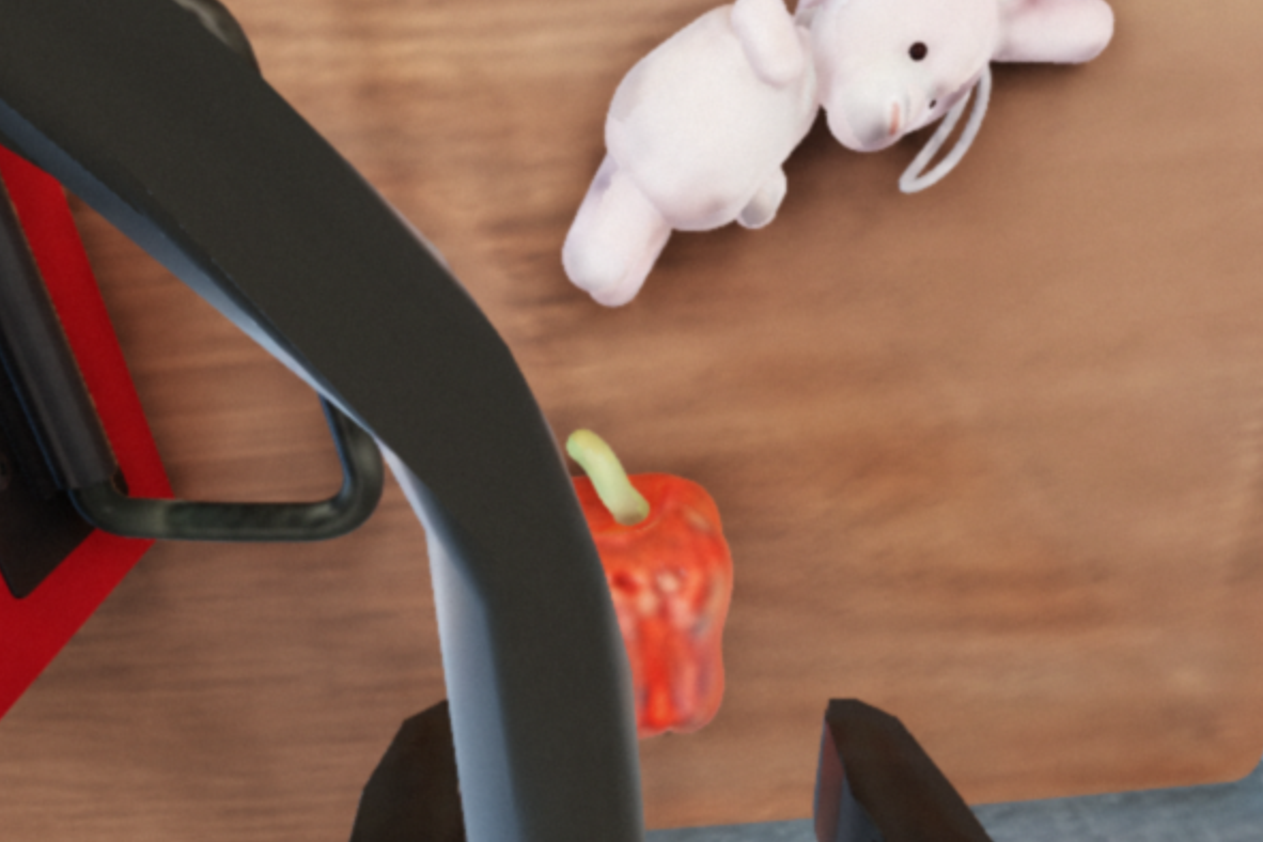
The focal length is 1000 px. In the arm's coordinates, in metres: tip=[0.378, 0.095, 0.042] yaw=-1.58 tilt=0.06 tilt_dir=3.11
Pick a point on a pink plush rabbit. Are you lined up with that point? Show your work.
Pink plush rabbit: pixel (689, 135)
Where the gripper would land: (646, 611)
Offset right in the image ≈ 0.007 m
Offset up in the image ≈ 0.091 m
Image right, in the arm's axes = (cos(yaw), sin(yaw)) = (cos(-1.58), sin(-1.58)) = (-0.009, -1.000)
Image up, in the arm's axes = (-sin(yaw), cos(yaw)) = (1.000, -0.009)
Move = offset right × image right + offset up × image up = 0.007 × (-0.009, -1.000) + 0.091 × (1.000, -0.009) = (0.091, -0.008) m
Goal = tip + move = (0.378, 0.095) + (0.091, -0.008) = (0.469, 0.087) m
Distance to move = √(0.091² + (-0.008)²) = 0.091 m
Lined up (within 0.02 m)? 0.091 ≥ 0.02, so no
